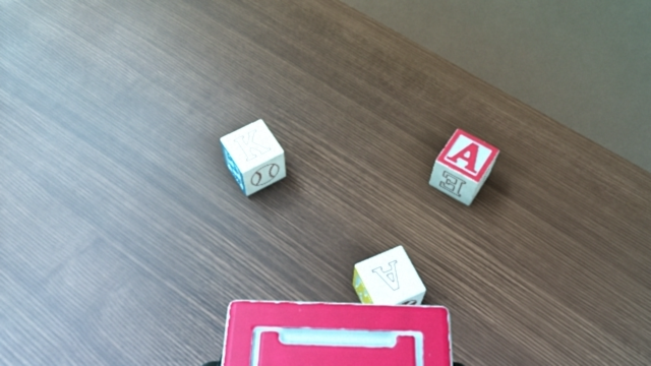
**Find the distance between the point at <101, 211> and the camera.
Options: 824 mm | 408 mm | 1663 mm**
408 mm

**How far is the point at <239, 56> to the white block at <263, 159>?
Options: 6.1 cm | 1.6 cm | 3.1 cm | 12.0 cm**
12.0 cm

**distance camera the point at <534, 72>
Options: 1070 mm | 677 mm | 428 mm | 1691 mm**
428 mm

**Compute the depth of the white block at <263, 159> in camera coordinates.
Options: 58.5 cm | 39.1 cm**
39.1 cm

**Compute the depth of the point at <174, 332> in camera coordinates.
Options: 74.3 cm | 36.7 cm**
36.7 cm

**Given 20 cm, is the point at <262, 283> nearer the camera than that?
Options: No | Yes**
No

